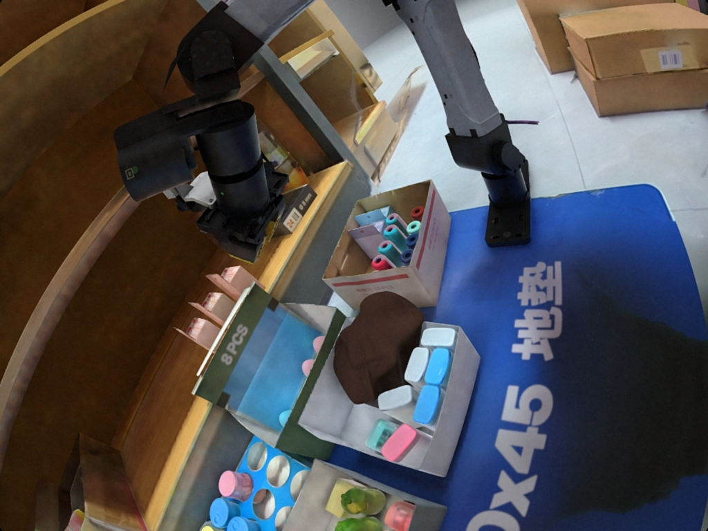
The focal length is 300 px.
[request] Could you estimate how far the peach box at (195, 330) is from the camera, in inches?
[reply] 15.4 inches
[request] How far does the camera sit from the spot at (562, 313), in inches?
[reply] 11.5 inches
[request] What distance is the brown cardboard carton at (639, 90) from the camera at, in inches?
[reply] 12.9 inches
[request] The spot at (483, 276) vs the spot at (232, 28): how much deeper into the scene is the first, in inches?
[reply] 8.5 inches
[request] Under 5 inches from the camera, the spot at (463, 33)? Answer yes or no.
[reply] no
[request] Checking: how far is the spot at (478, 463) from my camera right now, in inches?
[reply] 9.7 inches
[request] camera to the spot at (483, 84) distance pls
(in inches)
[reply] 12.2 inches
